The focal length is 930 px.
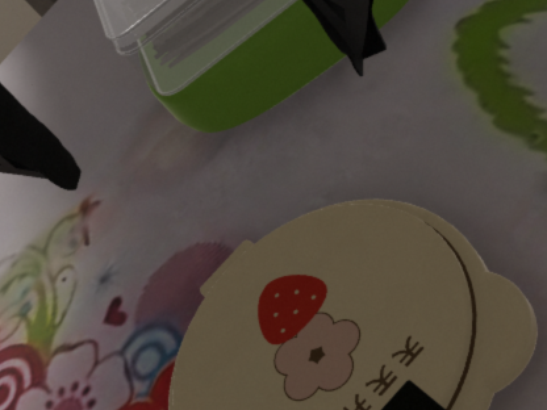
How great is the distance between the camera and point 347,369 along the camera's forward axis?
7.38 inches

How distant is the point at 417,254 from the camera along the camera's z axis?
19.6 cm

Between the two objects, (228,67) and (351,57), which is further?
(228,67)

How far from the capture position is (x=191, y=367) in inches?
8.35

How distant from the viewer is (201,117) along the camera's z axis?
10.67 inches

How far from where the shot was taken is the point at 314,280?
0.679ft

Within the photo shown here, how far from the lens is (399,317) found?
7.42 inches

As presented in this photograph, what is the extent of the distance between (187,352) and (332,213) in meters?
0.047

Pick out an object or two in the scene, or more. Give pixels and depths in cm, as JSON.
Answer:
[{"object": "cream cartoon compact", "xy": [375, 365], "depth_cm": 18.4}]

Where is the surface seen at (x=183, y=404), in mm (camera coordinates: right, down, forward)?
(-20, 44, 207)

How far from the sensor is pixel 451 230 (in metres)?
0.199

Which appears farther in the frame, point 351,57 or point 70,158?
point 70,158

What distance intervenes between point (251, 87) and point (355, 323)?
9.3 cm

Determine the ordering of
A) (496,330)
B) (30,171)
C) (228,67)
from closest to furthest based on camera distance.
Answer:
(496,330)
(30,171)
(228,67)

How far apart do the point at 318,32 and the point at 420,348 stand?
108mm

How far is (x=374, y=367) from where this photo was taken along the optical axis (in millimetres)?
184

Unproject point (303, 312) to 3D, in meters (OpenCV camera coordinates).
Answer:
(0.006, 0.023, 0.203)
